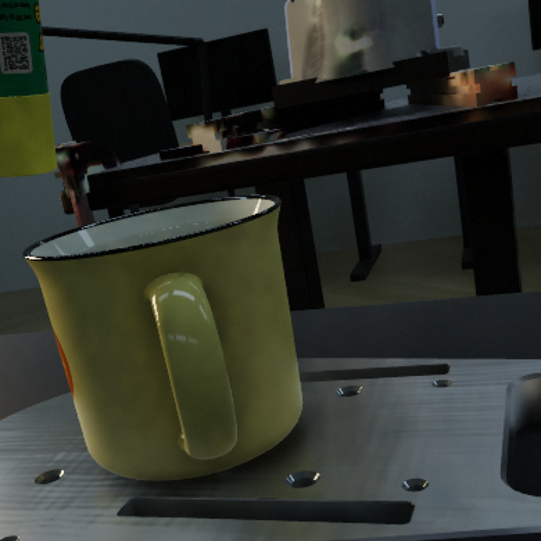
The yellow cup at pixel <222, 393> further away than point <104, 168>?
Nope.
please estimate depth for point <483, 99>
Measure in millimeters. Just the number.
646
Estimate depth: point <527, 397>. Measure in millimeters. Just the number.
309
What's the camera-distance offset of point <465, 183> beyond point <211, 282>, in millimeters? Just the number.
846
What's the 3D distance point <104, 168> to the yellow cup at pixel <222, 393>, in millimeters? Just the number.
611
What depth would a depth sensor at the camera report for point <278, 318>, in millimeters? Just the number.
275
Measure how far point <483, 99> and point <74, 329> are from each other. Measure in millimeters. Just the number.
481
